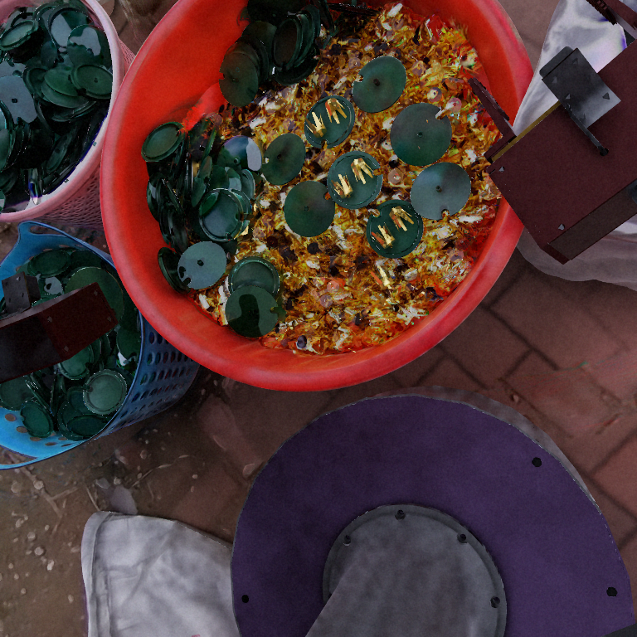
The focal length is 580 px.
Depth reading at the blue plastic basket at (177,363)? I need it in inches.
44.9 inches
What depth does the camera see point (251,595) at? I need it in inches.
34.7 inches
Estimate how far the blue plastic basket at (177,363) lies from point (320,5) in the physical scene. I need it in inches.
26.9 inches
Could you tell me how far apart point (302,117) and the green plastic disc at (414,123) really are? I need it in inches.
7.4 inches
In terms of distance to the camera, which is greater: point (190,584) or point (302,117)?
point (190,584)
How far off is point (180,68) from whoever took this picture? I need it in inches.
34.6 inches
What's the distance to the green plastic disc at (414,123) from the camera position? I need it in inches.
28.8 inches
